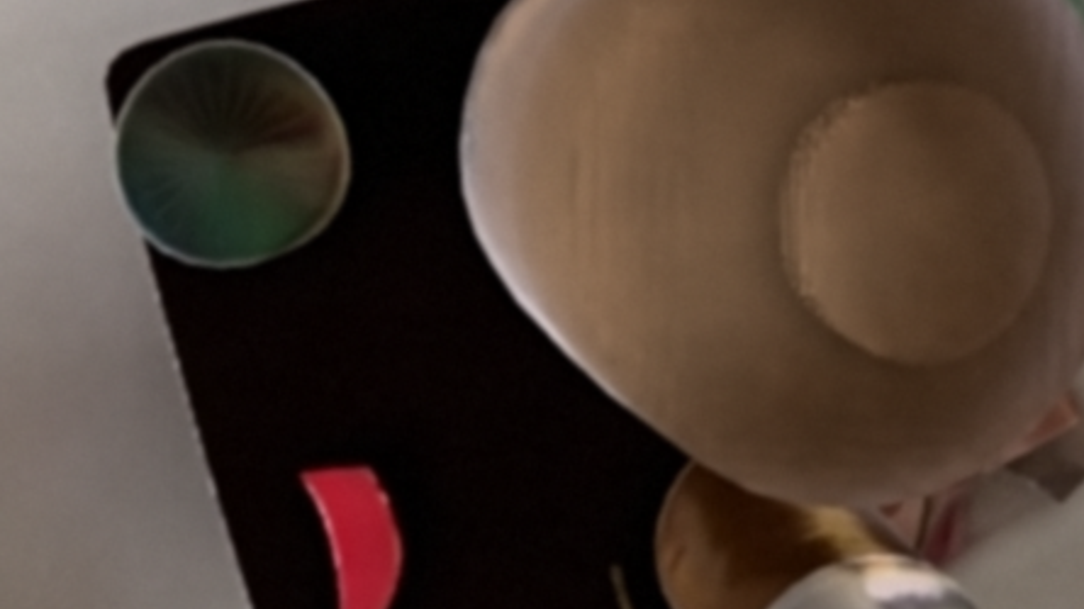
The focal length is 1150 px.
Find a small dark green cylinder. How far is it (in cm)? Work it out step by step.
Location: (247, 140)
Opposite edges: (117, 189), (335, 117)
Apparent size = sqrt((335 - 117)^2 + (189 - 117)^2) = 230 px
True size: about 3.5 cm
Distance from the camera = focal length * true size / apparent size = 1150 * 3.5 / 230 = 17.5 cm
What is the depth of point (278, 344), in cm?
21.5
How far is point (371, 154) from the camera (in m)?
0.209
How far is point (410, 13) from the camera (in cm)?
20.5
